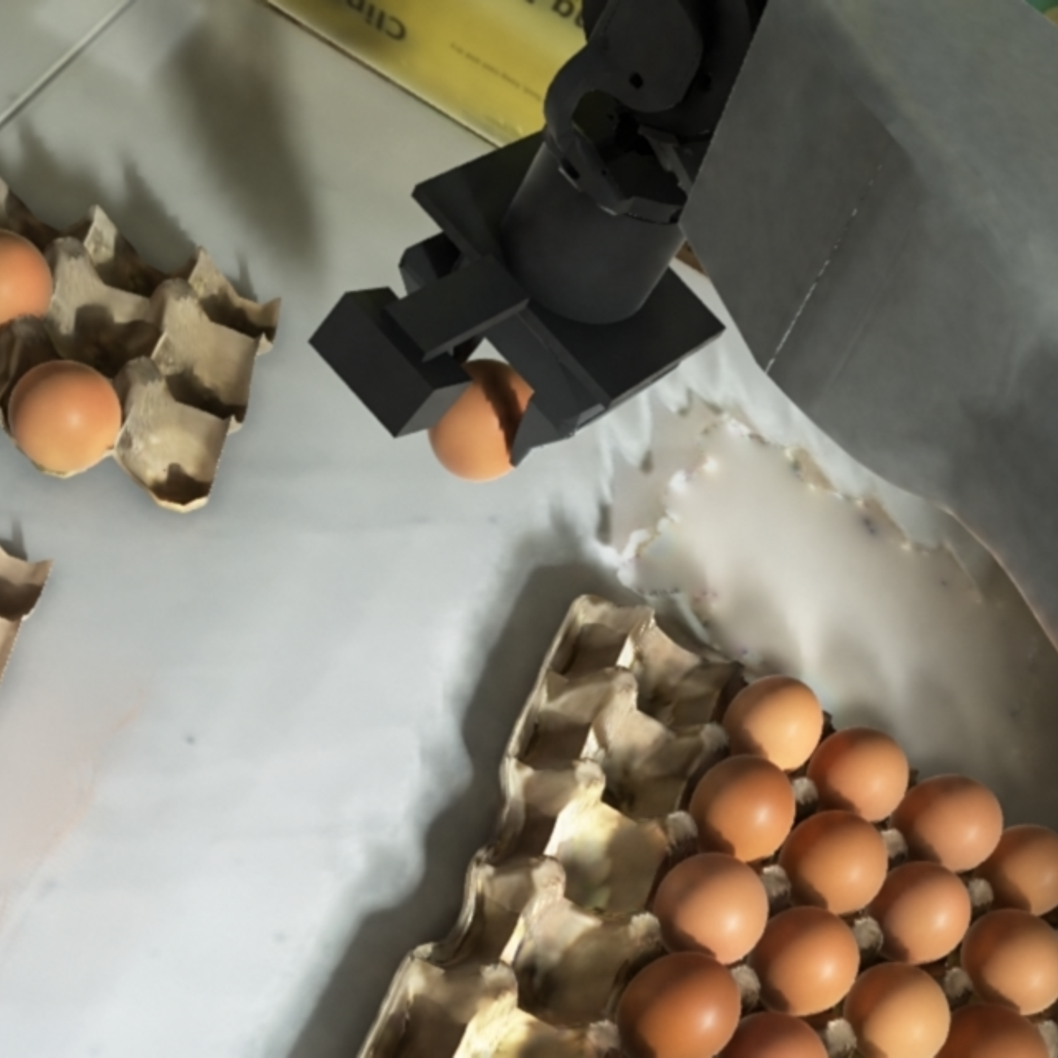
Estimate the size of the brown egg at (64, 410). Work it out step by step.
Actual size ≈ 4.5 cm
Endpoints: (64, 360), (64, 471)
Apparent size = 471 - 360 = 111 px
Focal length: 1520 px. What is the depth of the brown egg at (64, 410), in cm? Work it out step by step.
Distance from the camera = focal length · actual size / apparent size = 1520 · 4.5 / 111 = 61.6 cm
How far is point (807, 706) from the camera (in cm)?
66.5
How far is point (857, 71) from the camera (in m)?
0.362
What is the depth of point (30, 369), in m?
0.620
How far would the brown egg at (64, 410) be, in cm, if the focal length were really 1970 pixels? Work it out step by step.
Distance from the camera = focal length · actual size / apparent size = 1970 · 4.5 / 111 = 79.9 cm
